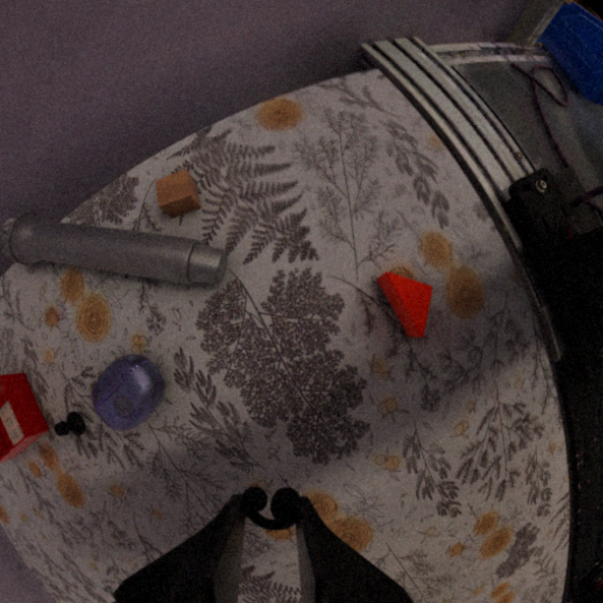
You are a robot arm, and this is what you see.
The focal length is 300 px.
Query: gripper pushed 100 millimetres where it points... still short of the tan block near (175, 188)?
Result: no
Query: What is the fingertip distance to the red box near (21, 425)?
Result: 238 millimetres
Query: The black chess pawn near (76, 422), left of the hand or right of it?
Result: left
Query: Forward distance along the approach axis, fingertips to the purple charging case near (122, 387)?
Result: 59 millimetres
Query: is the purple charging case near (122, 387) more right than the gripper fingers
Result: no
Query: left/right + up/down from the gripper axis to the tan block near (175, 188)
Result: left by 72 millimetres and up by 197 millimetres
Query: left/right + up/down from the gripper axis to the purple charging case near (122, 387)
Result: left by 106 millimetres and up by 54 millimetres
